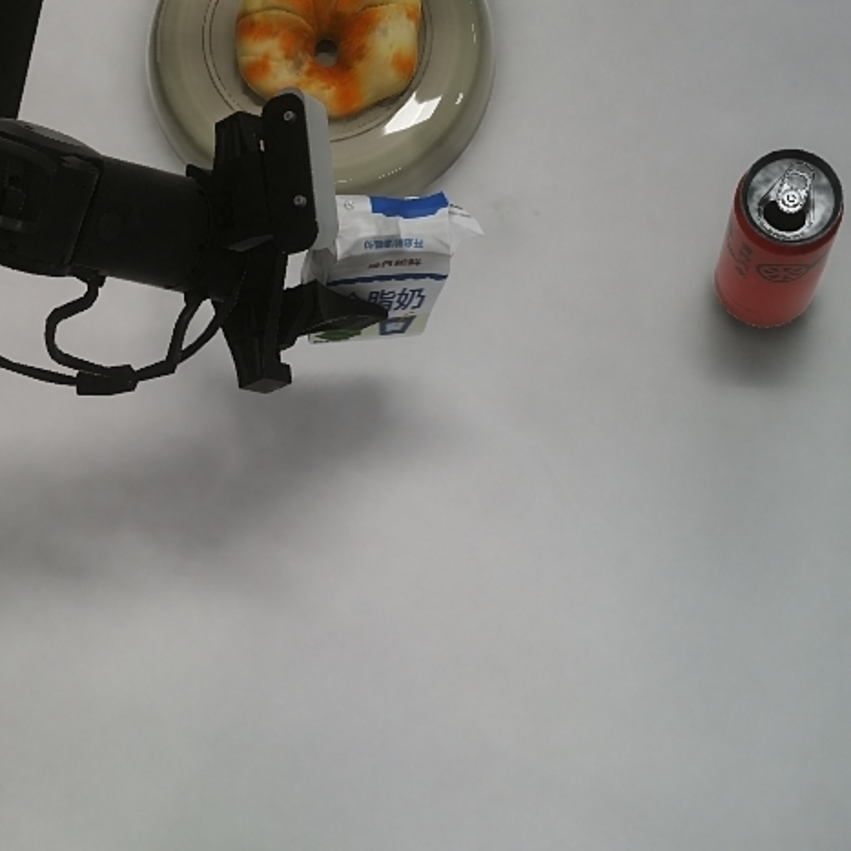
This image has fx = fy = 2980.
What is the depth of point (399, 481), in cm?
169.4
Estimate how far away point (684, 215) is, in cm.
172.4
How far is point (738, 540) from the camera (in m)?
1.673
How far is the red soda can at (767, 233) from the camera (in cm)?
158.7
